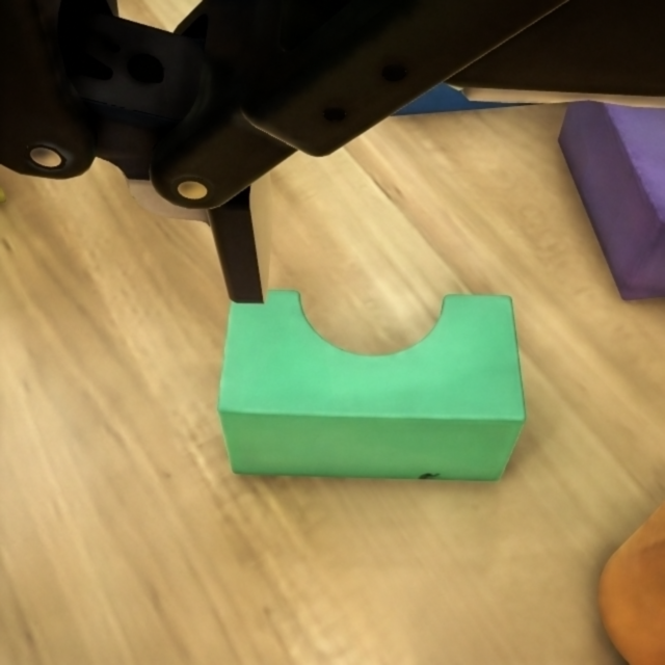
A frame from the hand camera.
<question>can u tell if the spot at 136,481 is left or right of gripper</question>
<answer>My answer: left.</answer>
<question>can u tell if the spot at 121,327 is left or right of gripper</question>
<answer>My answer: left.</answer>
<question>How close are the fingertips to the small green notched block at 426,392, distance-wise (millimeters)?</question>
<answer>Around 34mm to the small green notched block at 426,392.</answer>
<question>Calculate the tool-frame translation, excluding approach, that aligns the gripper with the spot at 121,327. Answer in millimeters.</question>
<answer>Aligning the claw with the spot at 121,327 in the end effector's frame takes 96mm left and 26mm up.</answer>
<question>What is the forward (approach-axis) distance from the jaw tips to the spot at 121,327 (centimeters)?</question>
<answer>That'd be 7.8cm.</answer>
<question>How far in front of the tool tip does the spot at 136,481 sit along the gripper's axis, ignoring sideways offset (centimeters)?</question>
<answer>I'd say 6.9cm.</answer>
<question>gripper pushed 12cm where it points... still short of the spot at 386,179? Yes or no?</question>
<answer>No</answer>
